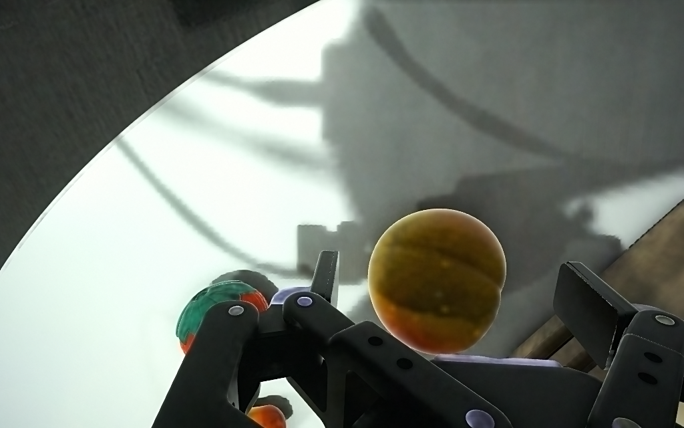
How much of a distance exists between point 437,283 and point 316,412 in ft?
0.206

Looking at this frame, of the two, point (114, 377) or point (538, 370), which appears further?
point (114, 377)

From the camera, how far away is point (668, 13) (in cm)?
16.8

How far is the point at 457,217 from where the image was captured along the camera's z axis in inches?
6.32

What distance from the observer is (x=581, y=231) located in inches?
7.79

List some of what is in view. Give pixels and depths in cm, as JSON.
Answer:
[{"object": "round fruit", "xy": [449, 275], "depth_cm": 14.5}]

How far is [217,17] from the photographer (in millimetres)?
853

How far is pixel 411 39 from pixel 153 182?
14.0cm

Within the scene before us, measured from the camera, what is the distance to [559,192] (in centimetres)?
19.2

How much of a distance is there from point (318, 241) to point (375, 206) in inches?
1.37

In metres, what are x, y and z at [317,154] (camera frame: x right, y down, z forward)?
(-0.012, -0.029, 0.191)

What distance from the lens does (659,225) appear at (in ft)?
0.629

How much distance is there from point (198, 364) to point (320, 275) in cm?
5.4

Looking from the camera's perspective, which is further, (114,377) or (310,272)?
(114,377)

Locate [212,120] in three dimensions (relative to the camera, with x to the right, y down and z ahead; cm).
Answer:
(-6.1, -4.4, 18.9)

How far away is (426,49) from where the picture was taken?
17.5 cm

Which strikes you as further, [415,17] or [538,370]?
[415,17]

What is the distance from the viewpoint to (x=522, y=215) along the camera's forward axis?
197 millimetres
